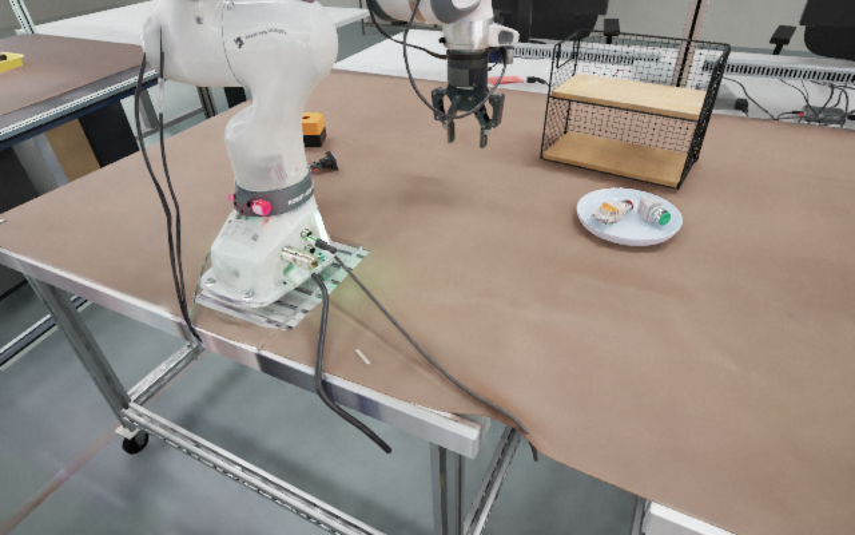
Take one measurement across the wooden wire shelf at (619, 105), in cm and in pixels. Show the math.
Physical size ≈ 34.0 cm
Endpoints: (547, 96), (710, 117)
Size in the image = sqrt((710 - 547)^2 + (117 - 96)^2) = 164 px
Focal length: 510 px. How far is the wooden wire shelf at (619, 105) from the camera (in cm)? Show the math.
Depth = focal length * physical size / size in the image = 510 * 34.0 / 164 = 105.7 cm
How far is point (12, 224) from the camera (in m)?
1.026
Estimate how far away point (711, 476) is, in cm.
54.4
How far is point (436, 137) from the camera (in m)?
1.305
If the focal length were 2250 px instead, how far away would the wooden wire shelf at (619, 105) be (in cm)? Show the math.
Depth = focal length * physical size / size in the image = 2250 * 34.0 / 164 = 466.5 cm
